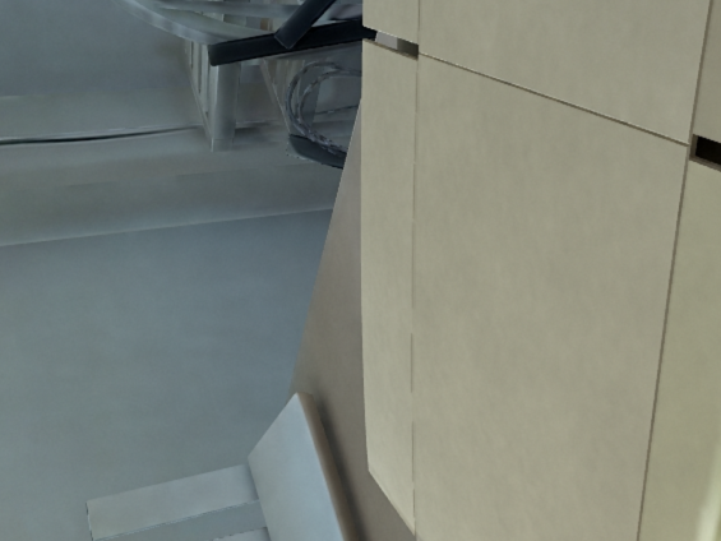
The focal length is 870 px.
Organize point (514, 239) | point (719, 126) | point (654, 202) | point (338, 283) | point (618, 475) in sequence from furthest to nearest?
point (338, 283), point (514, 239), point (618, 475), point (654, 202), point (719, 126)

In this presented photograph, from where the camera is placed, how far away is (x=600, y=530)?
24.4cm

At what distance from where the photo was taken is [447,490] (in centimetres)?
33.7

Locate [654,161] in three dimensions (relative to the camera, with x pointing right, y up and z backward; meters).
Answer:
(0.066, 0.025, -0.195)

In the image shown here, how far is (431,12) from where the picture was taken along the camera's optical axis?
288 mm

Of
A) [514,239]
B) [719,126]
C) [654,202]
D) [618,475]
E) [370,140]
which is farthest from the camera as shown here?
[370,140]

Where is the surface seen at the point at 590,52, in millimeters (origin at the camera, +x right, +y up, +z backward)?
(56, 53, -212)

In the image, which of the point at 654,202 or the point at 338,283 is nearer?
the point at 654,202

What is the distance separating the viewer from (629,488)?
22.7cm

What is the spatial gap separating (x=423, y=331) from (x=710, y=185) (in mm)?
164

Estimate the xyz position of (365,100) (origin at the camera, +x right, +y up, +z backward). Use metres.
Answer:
(0.002, 0.068, -0.353)

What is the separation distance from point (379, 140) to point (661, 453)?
0.580 feet

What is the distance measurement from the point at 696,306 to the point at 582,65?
0.218ft

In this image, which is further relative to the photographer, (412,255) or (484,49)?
(412,255)

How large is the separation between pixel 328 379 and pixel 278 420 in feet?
0.26

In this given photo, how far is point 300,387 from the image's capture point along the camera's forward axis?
77.0 centimetres

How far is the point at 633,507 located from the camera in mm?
227

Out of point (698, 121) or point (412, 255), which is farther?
point (412, 255)

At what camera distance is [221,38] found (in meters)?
0.91

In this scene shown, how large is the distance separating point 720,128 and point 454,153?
0.389 feet

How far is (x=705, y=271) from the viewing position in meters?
0.19

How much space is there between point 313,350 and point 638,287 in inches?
20.43

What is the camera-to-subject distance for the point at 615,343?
0.22 meters
